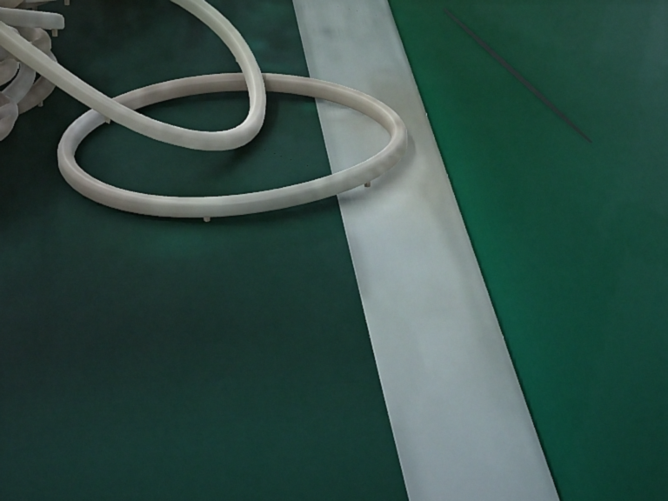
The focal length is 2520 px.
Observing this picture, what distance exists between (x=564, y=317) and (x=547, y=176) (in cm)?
12.9

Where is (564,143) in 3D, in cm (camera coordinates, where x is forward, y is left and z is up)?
(101.0, -9.2, 4.3)

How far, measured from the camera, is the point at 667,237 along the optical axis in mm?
921

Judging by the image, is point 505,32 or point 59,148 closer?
point 59,148

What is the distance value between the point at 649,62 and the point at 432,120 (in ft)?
0.38

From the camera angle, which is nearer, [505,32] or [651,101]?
[651,101]

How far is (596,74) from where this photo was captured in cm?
108.3

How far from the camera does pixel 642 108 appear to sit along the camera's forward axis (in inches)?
41.11

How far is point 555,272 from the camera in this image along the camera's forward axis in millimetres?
896

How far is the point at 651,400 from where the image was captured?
804 mm

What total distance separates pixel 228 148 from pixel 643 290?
0.625 feet

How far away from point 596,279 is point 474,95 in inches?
7.58

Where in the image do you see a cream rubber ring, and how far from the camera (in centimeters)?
(165, 136), 96.0 centimeters

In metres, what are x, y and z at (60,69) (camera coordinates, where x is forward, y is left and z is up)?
(0.947, 0.103, 0.068)

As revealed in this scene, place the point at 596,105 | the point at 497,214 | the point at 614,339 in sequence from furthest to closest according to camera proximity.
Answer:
the point at 596,105 → the point at 497,214 → the point at 614,339

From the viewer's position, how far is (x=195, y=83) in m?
1.05

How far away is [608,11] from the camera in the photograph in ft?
3.81

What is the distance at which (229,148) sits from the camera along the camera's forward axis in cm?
98.6
